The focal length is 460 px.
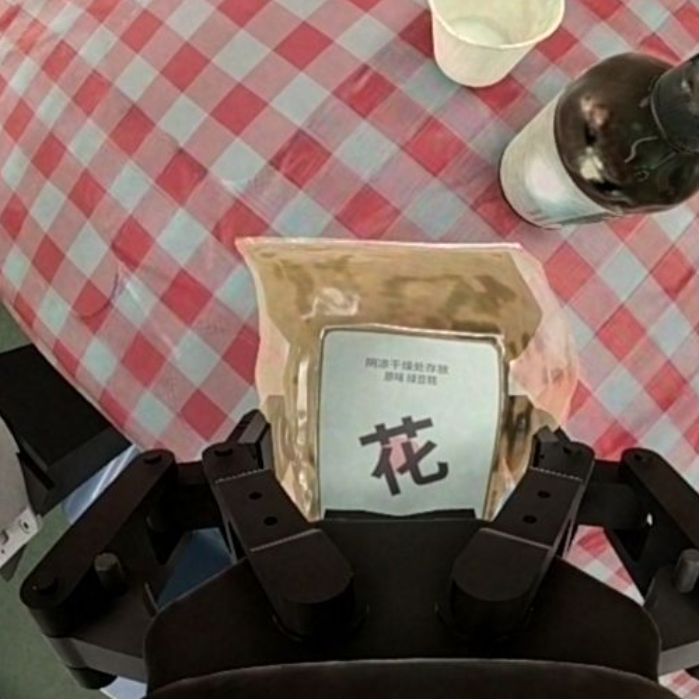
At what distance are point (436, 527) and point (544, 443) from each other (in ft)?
0.153

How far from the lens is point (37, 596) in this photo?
60 millimetres

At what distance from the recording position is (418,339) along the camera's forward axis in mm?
110

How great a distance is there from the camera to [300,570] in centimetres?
6.1

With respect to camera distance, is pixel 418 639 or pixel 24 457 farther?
pixel 24 457

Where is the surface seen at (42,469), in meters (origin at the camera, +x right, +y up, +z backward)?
(-0.297, -0.111, -0.363)

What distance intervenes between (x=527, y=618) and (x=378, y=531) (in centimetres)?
3.3

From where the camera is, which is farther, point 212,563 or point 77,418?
point 212,563

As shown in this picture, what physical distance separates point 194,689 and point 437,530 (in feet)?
0.198

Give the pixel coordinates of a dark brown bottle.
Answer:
(601, 156)

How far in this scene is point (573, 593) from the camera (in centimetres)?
6.1

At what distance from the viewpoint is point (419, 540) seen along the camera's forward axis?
7.9 cm

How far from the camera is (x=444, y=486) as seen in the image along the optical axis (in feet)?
0.383

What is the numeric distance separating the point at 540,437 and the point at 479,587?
68mm

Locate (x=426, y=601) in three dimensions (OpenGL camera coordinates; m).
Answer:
(0.011, -0.040, -0.064)

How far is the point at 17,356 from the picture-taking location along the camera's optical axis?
1.388 feet

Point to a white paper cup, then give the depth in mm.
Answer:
(479, 46), 185 mm

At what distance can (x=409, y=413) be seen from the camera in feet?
0.373

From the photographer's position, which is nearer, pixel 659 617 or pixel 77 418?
pixel 659 617
